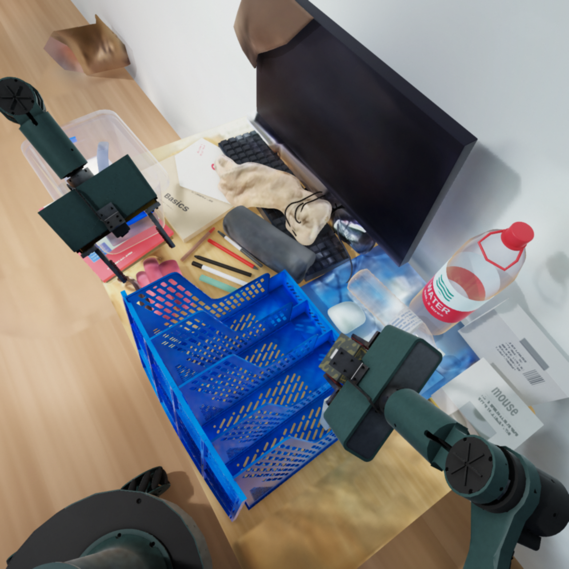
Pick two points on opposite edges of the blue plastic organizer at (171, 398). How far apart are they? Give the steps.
True size ≈ 33.3 cm
Edge pixels: (130, 327), (239, 512)
Size in pixels = √((239 - 130)² + (512 - 327)²) = 215 px
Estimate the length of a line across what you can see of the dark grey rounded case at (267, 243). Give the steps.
True size ≈ 22.1 cm
Edge pixels: (225, 216), (307, 270)
Size in pixels = √((307 - 225)² + (270 - 216)²) = 98 px
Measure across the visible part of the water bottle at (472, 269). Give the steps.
True size ≈ 9.3 cm
Edge pixels: (456, 251), (494, 295)
Size in pixels = √((494 - 456)² + (295 - 251)²) = 58 px
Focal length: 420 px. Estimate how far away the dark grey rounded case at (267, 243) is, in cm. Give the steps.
Distance from the camera = focal length × true size / size in pixels = 420 × 22.1 / 98 = 94.7 cm
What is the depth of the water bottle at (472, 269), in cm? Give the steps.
Distance from the camera = focal length × true size / size in pixels = 420 × 9.3 / 58 = 67.3 cm
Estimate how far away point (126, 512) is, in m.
1.05
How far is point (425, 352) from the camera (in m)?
0.48
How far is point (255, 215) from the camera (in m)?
0.92
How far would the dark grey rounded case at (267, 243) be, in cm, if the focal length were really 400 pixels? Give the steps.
Distance from the camera = focal length × true size / size in pixels = 400 × 22.1 / 98 = 90.2 cm
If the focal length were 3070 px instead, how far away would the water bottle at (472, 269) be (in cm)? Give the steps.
Distance from the camera = focal length × true size / size in pixels = 3070 × 9.3 / 58 = 492.3 cm
